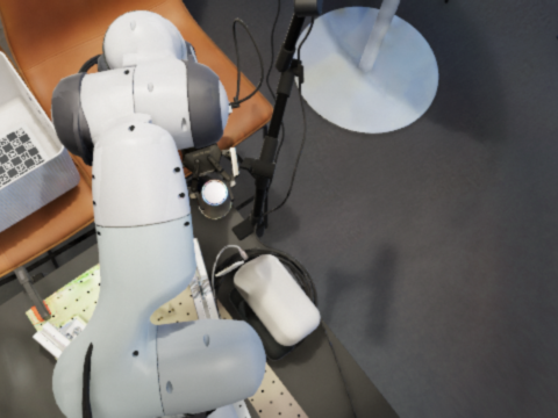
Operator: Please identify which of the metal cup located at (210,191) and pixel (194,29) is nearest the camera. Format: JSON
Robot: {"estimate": "metal cup located at (210,191)"}
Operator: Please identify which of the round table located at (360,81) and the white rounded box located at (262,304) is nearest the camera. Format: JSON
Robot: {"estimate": "white rounded box"}
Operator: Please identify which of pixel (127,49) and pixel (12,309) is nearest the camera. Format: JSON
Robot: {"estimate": "pixel (127,49)"}
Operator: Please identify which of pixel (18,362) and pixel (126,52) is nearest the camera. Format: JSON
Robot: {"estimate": "pixel (126,52)"}
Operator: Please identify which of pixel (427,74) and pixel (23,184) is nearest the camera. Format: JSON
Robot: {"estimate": "pixel (23,184)"}
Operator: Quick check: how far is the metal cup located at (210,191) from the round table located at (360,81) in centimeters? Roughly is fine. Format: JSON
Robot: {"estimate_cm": 128}
